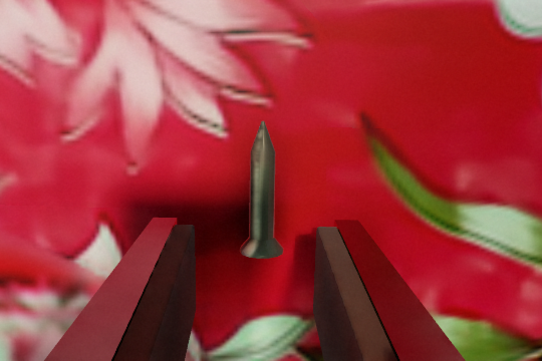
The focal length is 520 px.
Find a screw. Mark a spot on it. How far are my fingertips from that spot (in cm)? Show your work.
Where the fingertips would meet: at (255, 268), depth ≈ 8.4 cm
Screw: at (264, 149), depth ≈ 9.2 cm
Forward = object depth − fingertip depth = 9.2 − 8.4 = 0.8 cm
Right of the fingertips ≈ 0.2 cm
Down from the fingertips ≈ -2.0 cm
Distance = √(forward² + right² + down²) = √(0.8² + 0.2² + (-2.0)²) = 2.2 cm
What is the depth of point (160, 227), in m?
0.079
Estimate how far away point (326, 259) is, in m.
0.070
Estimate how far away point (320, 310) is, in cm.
7.6
